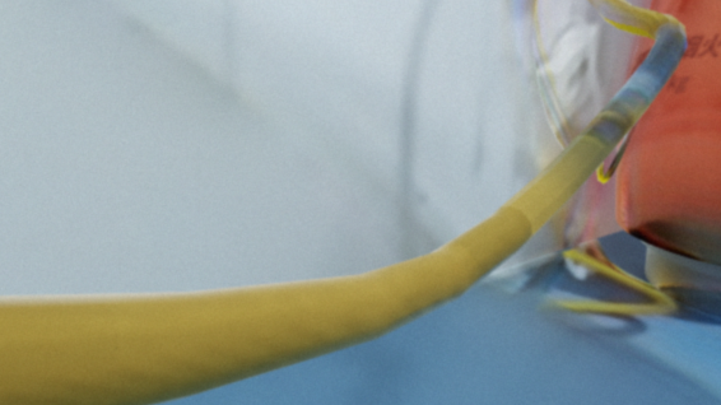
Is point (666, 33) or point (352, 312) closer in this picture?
point (352, 312)

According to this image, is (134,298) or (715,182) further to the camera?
(715,182)

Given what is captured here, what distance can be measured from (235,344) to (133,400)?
0.074ft

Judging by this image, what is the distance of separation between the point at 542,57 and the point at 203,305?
66.8cm

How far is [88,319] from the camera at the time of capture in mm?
91

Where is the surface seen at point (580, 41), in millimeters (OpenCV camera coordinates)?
(292, -214, 611)

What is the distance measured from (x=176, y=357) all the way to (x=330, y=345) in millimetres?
52

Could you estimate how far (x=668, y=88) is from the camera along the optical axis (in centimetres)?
56.3

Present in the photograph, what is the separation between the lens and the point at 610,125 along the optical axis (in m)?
0.30

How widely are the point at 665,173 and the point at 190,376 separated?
63.8 cm

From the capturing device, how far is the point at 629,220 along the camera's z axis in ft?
2.18

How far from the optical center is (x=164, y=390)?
0.10m

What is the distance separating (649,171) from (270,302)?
628mm

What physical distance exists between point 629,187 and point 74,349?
70.8 centimetres

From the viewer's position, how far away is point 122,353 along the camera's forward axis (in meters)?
0.09

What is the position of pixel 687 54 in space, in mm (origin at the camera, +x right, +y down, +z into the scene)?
(384, -174, 535)

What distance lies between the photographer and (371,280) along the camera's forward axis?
168 mm

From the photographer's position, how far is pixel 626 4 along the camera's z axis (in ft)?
1.28

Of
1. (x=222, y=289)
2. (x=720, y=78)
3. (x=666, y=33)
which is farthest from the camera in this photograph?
(x=720, y=78)

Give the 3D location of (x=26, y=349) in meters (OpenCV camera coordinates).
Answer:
(-0.050, 0.022, 0.081)

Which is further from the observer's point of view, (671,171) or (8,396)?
(671,171)

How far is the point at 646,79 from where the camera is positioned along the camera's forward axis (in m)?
0.32

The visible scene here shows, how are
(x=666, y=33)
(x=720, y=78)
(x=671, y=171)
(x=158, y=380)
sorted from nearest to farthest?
(x=158, y=380) < (x=666, y=33) < (x=720, y=78) < (x=671, y=171)
